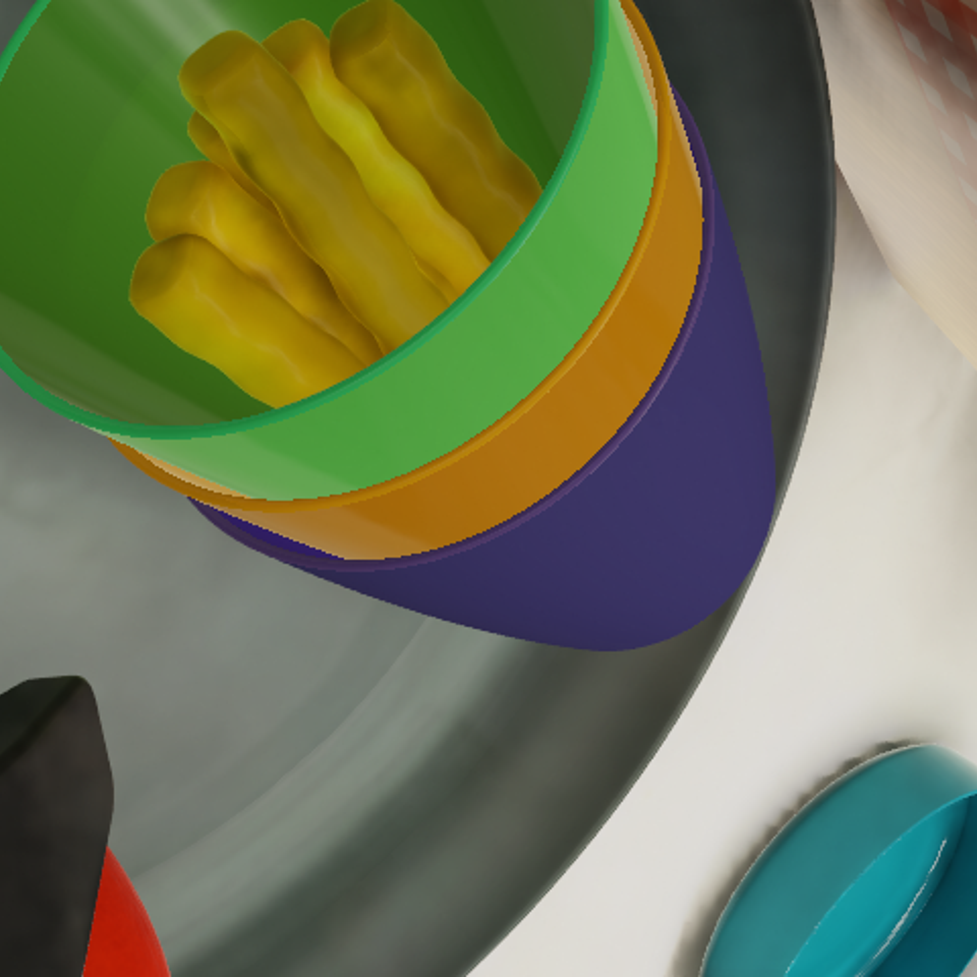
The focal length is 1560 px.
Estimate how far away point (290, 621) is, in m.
0.261
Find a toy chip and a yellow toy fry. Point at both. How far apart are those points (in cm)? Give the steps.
Toy chip: pixel (257, 123), depth ≈ 18.4 cm
Yellow toy fry: pixel (418, 80), depth ≈ 19.5 cm
Difference across the image ≈ 1.9 cm
Depth difference = 19.5 - 18.4 = 1.1 cm
Total distance = √(difference across the image² + depth difference²) = √(1.9² + 1.1²) = 2.2 cm
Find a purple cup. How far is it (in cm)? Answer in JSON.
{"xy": [680, 501], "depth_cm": 19.6}
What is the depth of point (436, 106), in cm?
19.9
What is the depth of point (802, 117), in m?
0.238
